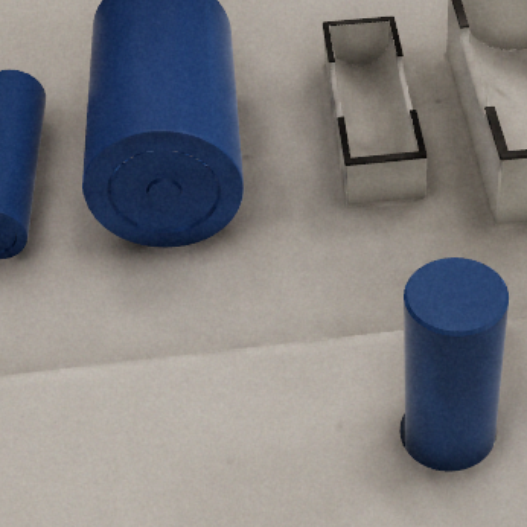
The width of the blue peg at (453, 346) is 16 millimeters.
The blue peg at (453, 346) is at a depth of 163 millimeters.
